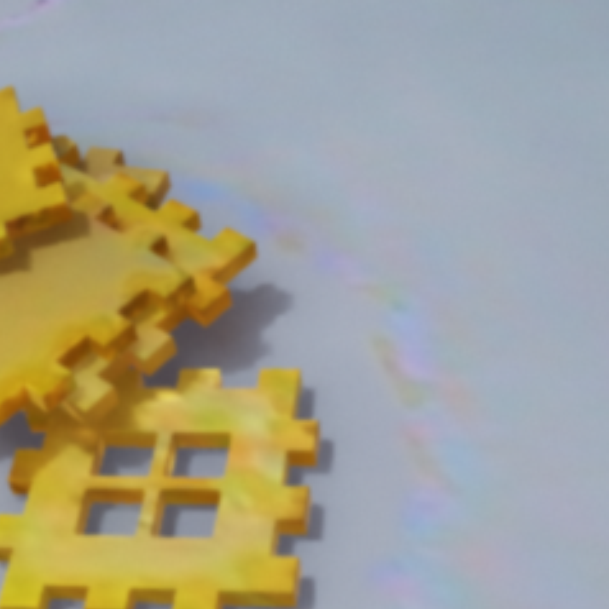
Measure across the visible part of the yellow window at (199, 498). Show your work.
True size ~ 4.7 cm
Edges: (28, 498), (311, 498)
Size in pixels = 311 - 28 = 283 px
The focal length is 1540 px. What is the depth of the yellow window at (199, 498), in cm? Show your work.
Distance = focal length * true size / size in pixels = 1540 * 4.7 / 283 = 25.6 cm
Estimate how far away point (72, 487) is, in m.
0.25
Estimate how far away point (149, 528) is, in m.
0.24
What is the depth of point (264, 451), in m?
0.25
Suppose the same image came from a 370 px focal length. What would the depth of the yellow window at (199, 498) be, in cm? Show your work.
Distance = focal length * true size / size in pixels = 370 * 4.7 / 283 = 6.1 cm
